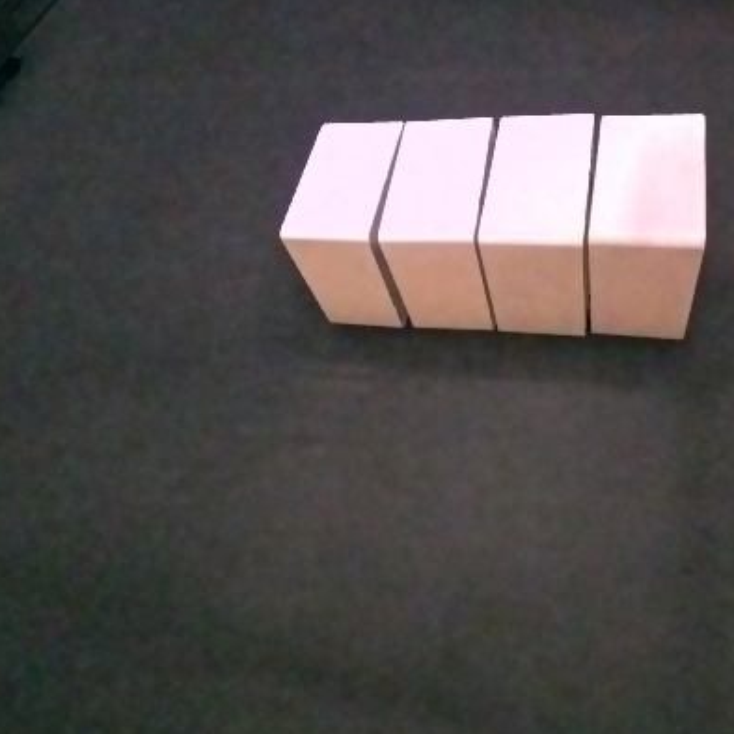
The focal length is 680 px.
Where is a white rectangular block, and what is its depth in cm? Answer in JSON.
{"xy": [639, 203], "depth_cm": 13.6}
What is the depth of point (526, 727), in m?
0.123
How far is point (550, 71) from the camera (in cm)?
22.0
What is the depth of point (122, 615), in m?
0.152
